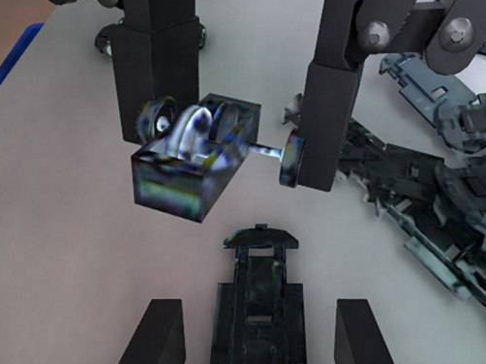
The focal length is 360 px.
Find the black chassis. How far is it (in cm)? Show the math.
Pixel: (234, 301)
Endpoints: (215, 303), (303, 304)
Size in pixels = √((303 - 215)² + (304 - 303)²) = 88 px
Actual size ≈ 3.0 cm
Depth = focal length · actual size / size in pixels = 360 · 3.0 / 88 = 12.3 cm
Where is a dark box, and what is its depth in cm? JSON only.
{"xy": [211, 160], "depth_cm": 4.7}
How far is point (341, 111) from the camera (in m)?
0.054
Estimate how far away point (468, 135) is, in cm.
16.4
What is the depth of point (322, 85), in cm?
5.3
